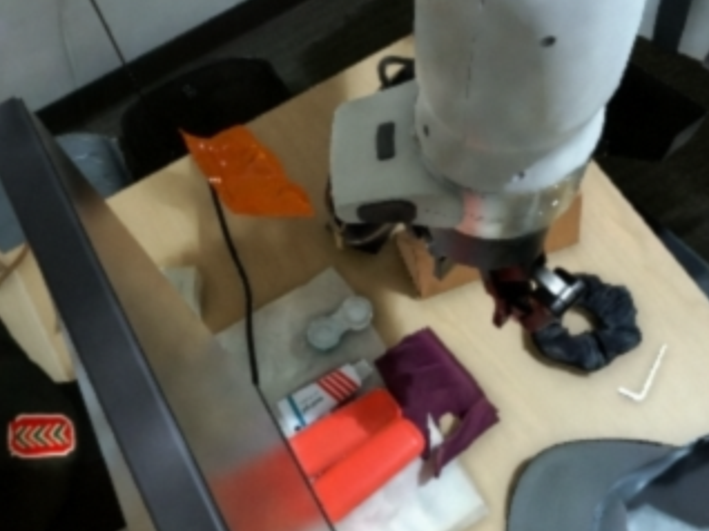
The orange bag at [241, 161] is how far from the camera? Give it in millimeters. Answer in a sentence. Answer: The image puts the orange bag at [241, 161] at a depth of 744 mm.
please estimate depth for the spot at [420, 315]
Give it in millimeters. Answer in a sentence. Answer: Looking through the camera, the spot at [420, 315] is about 732 mm away.
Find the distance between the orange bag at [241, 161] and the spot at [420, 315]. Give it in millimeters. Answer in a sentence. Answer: Between the orange bag at [241, 161] and the spot at [420, 315], the distance is 226 mm.
